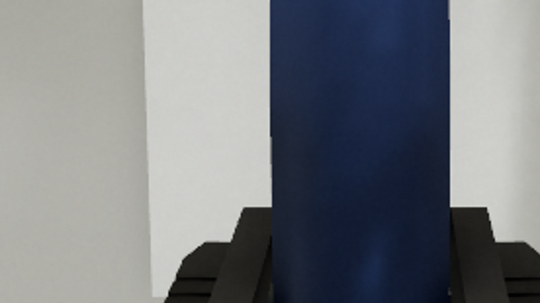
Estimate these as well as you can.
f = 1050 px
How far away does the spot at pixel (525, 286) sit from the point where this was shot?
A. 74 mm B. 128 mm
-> B
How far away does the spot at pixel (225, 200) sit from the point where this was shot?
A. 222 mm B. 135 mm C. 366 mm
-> A
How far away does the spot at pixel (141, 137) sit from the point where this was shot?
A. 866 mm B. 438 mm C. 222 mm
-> C
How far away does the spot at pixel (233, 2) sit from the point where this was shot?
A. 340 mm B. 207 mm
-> B
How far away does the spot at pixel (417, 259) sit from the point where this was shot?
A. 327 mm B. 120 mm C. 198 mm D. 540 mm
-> B
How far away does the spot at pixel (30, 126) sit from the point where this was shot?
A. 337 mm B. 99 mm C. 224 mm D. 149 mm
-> C
